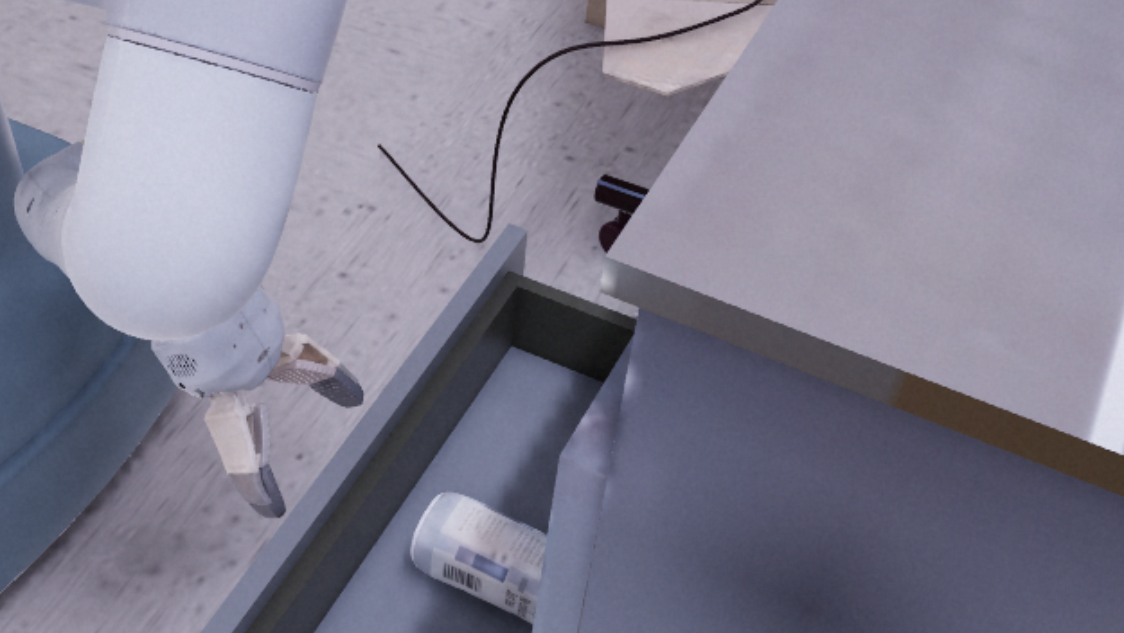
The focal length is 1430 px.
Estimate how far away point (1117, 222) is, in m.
0.45
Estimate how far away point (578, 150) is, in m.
1.80
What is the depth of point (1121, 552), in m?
0.42
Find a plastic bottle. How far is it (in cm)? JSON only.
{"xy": [454, 522], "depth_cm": 111.4}
